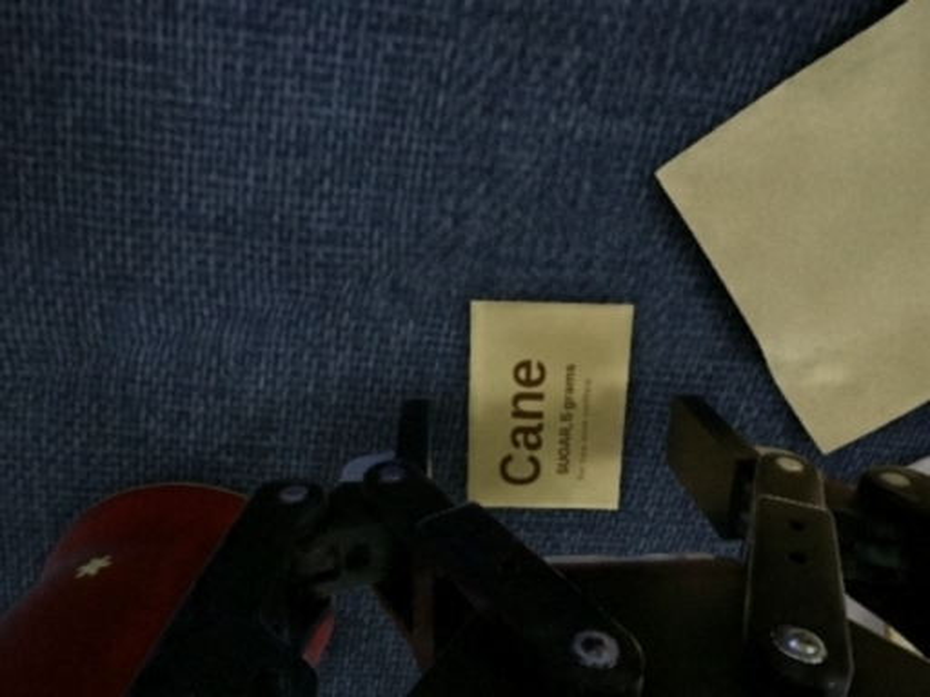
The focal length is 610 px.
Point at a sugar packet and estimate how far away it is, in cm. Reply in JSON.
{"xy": [538, 391], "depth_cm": 17.7}
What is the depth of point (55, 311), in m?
0.167
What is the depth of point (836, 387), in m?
0.181
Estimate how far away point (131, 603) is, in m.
0.142
